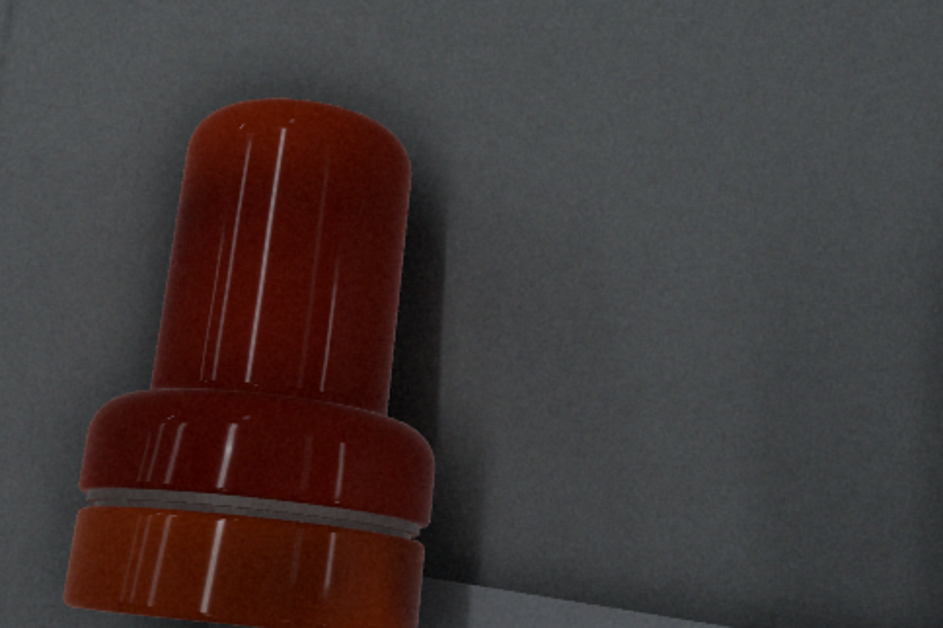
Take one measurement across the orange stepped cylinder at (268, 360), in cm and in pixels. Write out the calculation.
True span ≈ 3.0 cm
Edge pixels: (252, 516), (297, 99)
Span in the image = √((297 − 252)² + (516 − 99)²) = 419 px
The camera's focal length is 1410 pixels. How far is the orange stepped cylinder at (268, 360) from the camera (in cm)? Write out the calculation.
Distance from the camera = focal length × true span ÷ span in the image = 1410 × 3.0 ÷ 419 = 10.1 cm
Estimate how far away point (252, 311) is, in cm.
9.9
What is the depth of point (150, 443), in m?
0.094
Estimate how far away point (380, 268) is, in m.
0.104
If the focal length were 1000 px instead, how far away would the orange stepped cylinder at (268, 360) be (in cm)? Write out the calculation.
Distance from the camera = focal length × true span ÷ span in the image = 1000 × 3.0 ÷ 419 = 7.2 cm
